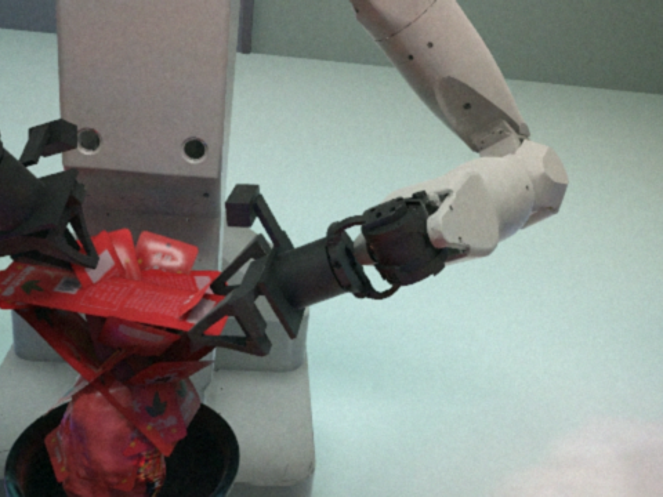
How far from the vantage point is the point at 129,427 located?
0.804 meters

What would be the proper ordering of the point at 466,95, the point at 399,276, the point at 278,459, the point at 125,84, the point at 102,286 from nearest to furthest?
the point at 399,276 → the point at 102,286 → the point at 125,84 → the point at 466,95 → the point at 278,459

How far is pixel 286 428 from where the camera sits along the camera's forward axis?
3.871ft

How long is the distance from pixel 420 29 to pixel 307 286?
0.414 meters

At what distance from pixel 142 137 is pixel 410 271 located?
388 mm

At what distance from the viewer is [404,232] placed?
670mm

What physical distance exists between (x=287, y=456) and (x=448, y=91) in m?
0.567

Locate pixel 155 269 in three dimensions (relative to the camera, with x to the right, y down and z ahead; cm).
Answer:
(-19.5, 2.4, 85.9)

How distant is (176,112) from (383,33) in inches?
11.10

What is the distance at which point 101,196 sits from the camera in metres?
0.964

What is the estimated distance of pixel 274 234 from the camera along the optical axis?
71.0cm

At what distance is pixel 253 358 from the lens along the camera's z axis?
130.0 centimetres

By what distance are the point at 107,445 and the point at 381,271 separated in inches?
13.67

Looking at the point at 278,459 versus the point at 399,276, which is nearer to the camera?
the point at 399,276

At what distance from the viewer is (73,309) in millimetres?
749

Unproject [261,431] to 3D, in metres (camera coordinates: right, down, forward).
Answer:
(-0.106, 0.278, 1.167)

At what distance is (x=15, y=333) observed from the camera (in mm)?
1262

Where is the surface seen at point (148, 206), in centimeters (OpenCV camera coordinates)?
(-23.2, -5.4, 98.3)

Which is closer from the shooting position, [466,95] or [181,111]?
[181,111]

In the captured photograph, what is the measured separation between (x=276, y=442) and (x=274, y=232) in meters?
0.533

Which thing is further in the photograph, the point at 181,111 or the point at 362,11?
the point at 362,11

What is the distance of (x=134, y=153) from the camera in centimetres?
90.4

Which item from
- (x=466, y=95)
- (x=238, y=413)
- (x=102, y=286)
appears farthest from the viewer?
(x=238, y=413)
